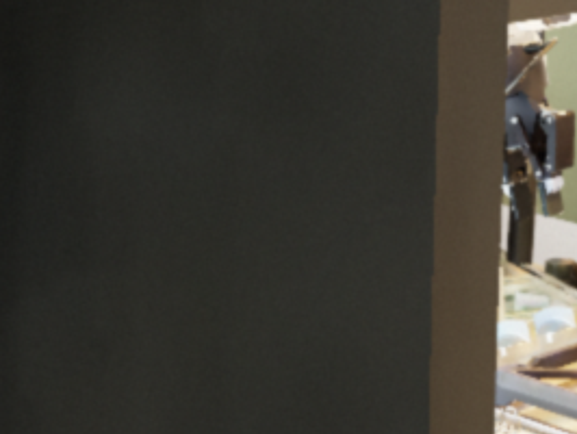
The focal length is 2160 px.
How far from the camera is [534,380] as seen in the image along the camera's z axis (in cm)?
200.7

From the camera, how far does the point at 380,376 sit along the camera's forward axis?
3.488 feet

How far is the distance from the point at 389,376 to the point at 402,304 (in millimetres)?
39

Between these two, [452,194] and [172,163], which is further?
[172,163]

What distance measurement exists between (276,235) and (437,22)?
16.5cm

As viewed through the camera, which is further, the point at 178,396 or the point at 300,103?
the point at 178,396

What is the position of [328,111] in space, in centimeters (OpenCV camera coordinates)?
(2.0, -5.2, 105.9)

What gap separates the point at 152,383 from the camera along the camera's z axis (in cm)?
120.1

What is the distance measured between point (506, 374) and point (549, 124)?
0.250 metres

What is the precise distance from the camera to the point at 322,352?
1.092 m

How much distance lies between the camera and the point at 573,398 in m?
1.971

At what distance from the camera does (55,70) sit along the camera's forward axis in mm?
1220

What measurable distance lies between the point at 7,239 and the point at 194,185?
182mm

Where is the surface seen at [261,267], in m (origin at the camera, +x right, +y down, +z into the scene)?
(-0.014, 0.026, 1.116)

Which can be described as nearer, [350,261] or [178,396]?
[350,261]

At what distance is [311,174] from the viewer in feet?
3.530

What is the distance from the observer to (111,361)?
1226 mm

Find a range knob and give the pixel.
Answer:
(554, 317)
